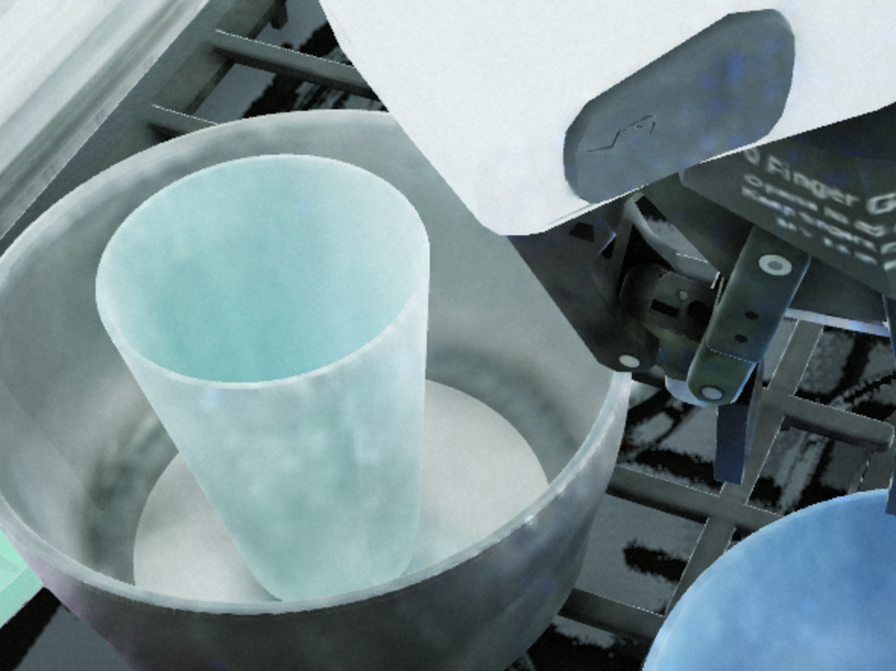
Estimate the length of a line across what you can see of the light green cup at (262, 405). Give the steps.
Physical size: about 13.3 cm
Endpoints: (262, 156), (262, 587)
Size in pixels = 587 - 156 = 431 px
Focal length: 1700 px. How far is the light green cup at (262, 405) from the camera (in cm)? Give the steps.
Distance = focal length * physical size / size in pixels = 1700 * 13.3 / 431 = 52.5 cm
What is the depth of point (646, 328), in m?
0.35
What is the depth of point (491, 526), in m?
0.56
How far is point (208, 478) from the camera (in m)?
0.48
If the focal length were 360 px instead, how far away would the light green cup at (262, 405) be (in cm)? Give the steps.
Distance = focal length * physical size / size in pixels = 360 * 13.3 / 431 = 11.1 cm
